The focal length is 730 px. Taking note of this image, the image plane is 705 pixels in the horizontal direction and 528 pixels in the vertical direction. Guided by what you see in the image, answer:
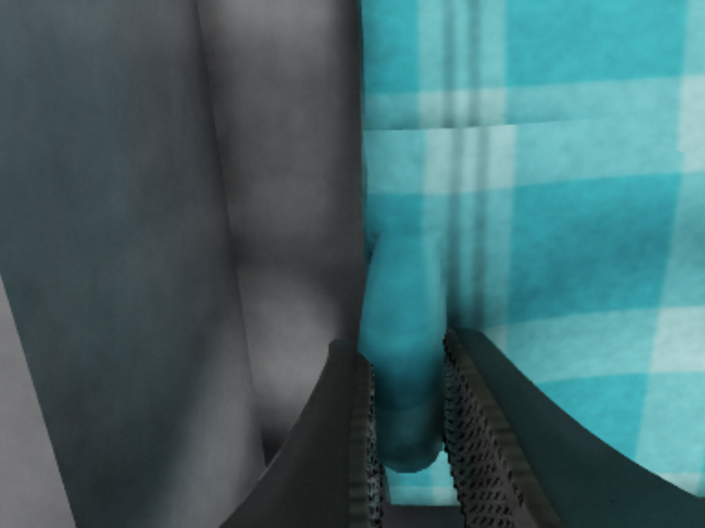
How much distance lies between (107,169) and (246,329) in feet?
0.231

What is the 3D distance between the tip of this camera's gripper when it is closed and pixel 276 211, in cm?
4.8

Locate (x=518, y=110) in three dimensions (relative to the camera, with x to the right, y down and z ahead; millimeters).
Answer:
(26, -24, 116)

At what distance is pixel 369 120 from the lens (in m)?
0.120

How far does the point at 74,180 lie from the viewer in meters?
0.094

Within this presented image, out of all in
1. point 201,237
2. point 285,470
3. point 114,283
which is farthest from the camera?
point 201,237

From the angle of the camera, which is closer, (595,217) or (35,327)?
(35,327)

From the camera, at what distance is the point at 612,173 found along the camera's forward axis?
11.6 cm

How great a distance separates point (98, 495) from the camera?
10.0 centimetres

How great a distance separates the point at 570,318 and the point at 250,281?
69mm

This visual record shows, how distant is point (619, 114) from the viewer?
0.376 ft

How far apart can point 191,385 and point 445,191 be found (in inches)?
2.32

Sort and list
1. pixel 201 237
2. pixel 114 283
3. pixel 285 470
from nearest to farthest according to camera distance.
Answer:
pixel 285 470 < pixel 114 283 < pixel 201 237

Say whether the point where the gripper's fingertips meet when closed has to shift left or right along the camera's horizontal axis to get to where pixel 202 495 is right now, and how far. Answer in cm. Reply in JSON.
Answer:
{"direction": "left", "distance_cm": 3.8}

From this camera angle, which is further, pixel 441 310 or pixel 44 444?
pixel 441 310

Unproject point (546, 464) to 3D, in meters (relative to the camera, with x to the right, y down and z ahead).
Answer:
(0.021, 0.022, 0.079)

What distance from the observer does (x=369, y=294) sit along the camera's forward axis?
0.360ft

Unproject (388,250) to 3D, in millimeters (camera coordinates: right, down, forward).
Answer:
(5, -2, 111)

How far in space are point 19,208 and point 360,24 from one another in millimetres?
62

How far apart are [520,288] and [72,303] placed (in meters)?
0.071

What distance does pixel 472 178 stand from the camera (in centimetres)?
11.3

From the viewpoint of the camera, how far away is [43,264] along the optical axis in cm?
8.7

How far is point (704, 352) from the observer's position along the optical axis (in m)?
0.134

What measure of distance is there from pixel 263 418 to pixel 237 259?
0.140 ft

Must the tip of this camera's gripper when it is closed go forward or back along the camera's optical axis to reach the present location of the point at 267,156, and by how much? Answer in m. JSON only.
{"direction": "forward", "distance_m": 0.024}

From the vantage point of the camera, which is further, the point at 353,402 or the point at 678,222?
the point at 678,222

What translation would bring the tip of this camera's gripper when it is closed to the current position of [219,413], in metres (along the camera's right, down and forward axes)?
(-0.036, 0.012, 0.025)
